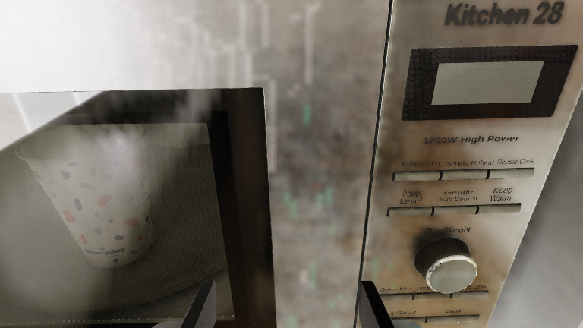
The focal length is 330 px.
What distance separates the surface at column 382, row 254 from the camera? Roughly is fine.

18 cm

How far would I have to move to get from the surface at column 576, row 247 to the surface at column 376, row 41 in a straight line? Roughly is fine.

18 cm

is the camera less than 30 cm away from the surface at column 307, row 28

yes

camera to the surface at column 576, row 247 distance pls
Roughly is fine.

19 cm

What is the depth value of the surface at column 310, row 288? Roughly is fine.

19 cm

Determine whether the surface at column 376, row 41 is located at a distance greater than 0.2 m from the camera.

no

